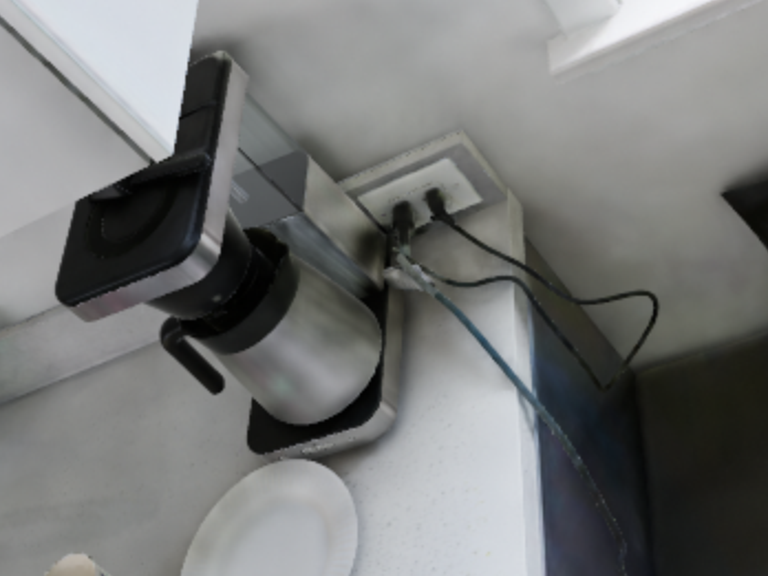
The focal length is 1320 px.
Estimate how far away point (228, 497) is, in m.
1.456
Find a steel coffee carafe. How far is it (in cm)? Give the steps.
Location: (312, 380)
Opposite edges: (238, 383), (330, 278)
Size in pixels = sqrt((330 - 238)**2 + (383 - 278)**2) = 140 px
True size ~ 14.4 cm
Distance from the camera = focal length * true size / size in pixels = 1320 * 14.4 / 140 = 135.8 cm
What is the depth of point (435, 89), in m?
1.374
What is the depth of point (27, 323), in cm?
169.2
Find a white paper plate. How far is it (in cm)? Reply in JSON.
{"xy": [307, 539], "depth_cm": 137.8}
